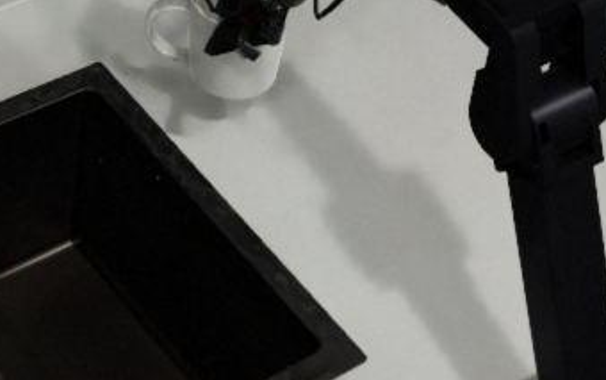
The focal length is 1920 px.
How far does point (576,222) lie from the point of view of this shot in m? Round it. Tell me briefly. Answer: Around 1.4 m.
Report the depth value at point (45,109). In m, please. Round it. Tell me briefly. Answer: About 1.8 m from the camera.
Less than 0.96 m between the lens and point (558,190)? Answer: Nope
